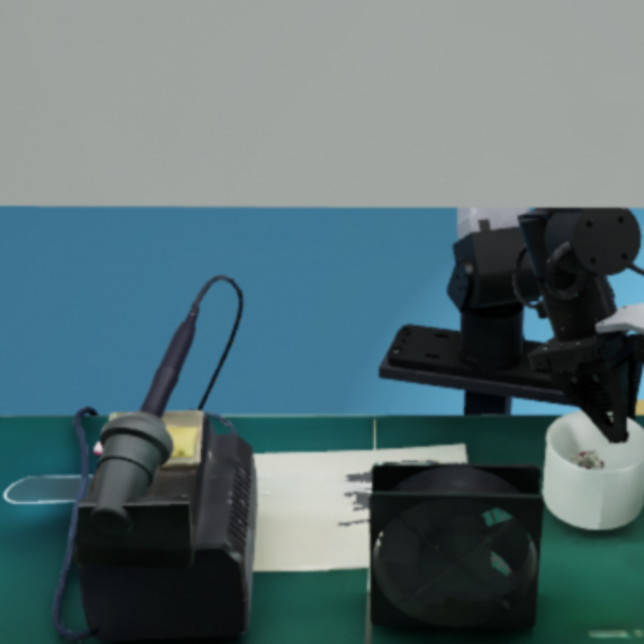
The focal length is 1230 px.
- the black fan width: 12.4 cm
- the soldering station at (186, 610)–the black soldering iron at (153, 400) distance: 15.2 cm
